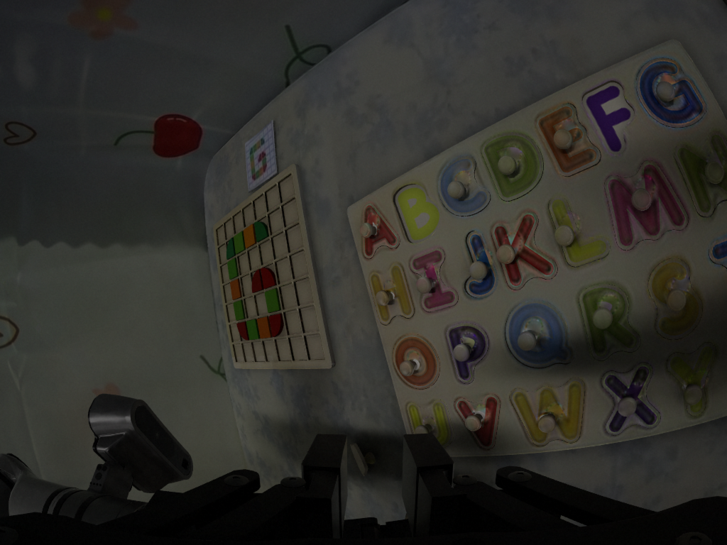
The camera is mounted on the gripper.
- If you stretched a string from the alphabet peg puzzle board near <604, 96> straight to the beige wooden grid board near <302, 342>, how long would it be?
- ~0.354 meters
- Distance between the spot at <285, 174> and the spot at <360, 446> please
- Looks like 0.302 meters.
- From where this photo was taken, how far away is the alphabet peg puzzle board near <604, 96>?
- It's 0.164 meters away.
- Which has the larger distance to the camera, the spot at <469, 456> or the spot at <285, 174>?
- My answer is the spot at <285, 174>.
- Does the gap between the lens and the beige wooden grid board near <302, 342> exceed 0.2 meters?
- yes
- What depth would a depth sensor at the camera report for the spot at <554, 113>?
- Looks like 0.185 meters.
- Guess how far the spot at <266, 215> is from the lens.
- It's about 0.402 meters away.
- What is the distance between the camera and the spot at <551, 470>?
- Depth: 0.200 meters.
